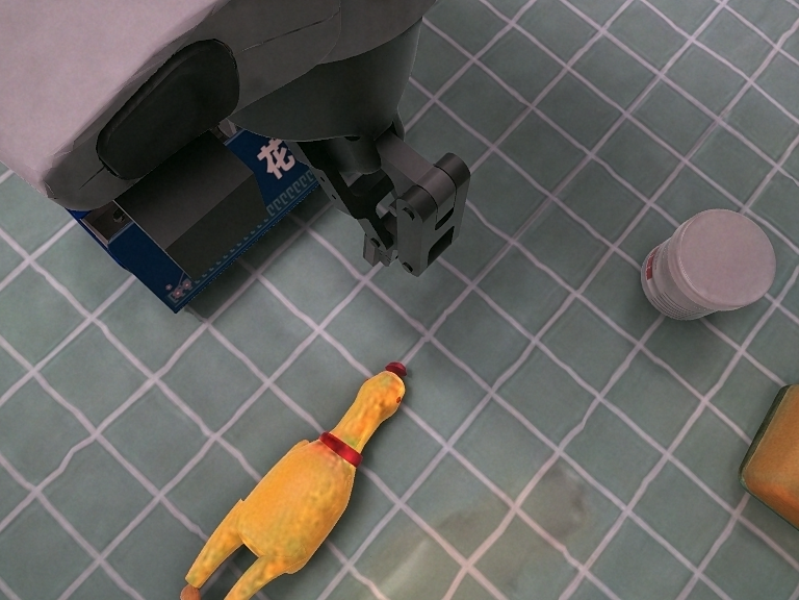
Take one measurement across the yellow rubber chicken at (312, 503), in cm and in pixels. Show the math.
Actual size: about 4.1 cm
Endpoints: (275, 465), (334, 525)
Apparent size = sqrt((334 - 275)^2 + (525 - 465)^2) = 84 px
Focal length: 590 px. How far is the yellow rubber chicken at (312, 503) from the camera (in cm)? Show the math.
Distance from the camera = focal length * actual size / apparent size = 590 * 4.1 / 84 = 28.8 cm
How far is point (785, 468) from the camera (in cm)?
29.9
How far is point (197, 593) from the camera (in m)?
0.27
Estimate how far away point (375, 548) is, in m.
0.30
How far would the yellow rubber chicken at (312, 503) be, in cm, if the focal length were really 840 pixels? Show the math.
Distance from the camera = focal length * actual size / apparent size = 840 * 4.1 / 84 = 41.0 cm
